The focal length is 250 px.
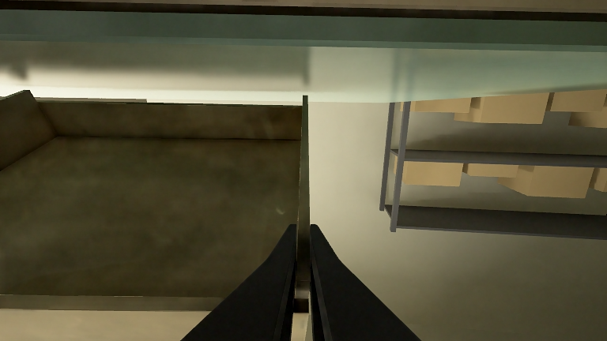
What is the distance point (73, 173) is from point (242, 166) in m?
0.166

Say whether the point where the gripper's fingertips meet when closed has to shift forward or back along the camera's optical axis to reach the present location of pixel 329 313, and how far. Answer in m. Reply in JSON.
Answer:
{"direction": "back", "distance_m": 0.061}

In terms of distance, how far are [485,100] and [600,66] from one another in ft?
6.139

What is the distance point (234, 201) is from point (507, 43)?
7.92 inches

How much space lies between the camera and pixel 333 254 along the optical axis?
0.081 m

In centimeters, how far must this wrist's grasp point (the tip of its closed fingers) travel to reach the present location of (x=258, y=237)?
8.5

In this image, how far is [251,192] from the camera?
0.230 m

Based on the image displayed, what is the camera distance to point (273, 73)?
0.141m

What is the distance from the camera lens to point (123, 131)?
303 millimetres

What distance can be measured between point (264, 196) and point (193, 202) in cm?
6.2

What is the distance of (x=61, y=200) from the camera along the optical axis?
218 mm

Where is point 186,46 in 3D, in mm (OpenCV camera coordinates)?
(-38, -41, 81)

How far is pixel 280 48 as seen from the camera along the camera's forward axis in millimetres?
82

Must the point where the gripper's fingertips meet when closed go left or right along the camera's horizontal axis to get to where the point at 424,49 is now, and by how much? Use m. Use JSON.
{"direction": "right", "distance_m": 0.039}

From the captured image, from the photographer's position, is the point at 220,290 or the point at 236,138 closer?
the point at 220,290

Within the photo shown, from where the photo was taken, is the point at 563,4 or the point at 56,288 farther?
the point at 56,288

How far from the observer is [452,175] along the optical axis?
1.758 meters

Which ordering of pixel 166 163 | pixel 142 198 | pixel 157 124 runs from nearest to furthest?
pixel 142 198, pixel 166 163, pixel 157 124

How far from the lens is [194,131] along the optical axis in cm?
30.3

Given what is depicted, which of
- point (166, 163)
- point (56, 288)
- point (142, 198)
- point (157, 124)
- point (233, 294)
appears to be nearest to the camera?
point (233, 294)

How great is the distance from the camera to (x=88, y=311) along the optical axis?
0.103 meters

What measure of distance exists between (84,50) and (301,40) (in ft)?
0.263

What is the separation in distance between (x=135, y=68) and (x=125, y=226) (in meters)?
0.128

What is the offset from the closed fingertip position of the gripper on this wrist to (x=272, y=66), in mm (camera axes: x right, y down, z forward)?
(-15, -79, 5)

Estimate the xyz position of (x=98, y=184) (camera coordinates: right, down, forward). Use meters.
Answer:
(-0.194, 0.013, 0.236)

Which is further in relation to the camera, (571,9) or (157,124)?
(157,124)

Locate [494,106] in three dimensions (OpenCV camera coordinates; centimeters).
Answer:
(122.9, -41.0, 160.8)
